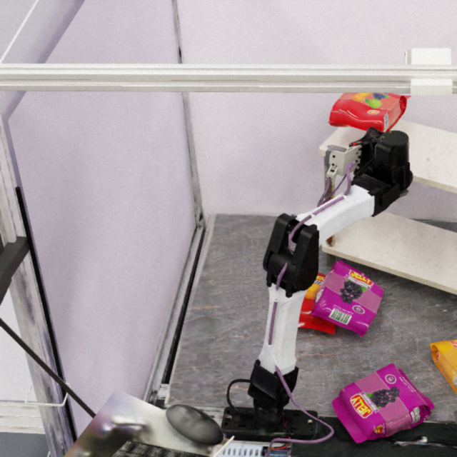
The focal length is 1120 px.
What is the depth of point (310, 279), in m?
2.16
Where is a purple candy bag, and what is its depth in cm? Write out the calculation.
Position in the image: (380, 413)
Edges: (343, 424), (416, 388)
Span in the image = sqrt((416 - 343)**2 + (424 - 388)**2) = 81 px
Physical span ~ 17.3 cm
Distance from the camera = focal length * physical span / span in the image = 1120 * 17.3 / 81 = 239.2 cm
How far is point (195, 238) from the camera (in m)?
2.99
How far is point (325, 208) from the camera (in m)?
2.18
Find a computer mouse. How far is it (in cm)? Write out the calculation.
Position in the image: (196, 420)
Edges: (167, 407), (221, 441)
Span in the image = sqrt((221 - 167)**2 + (441 - 407)**2) = 64 px
Physical span ~ 11.0 cm
Distance from the camera = focal length * physical span / span in the image = 1120 * 11.0 / 64 = 192.5 cm
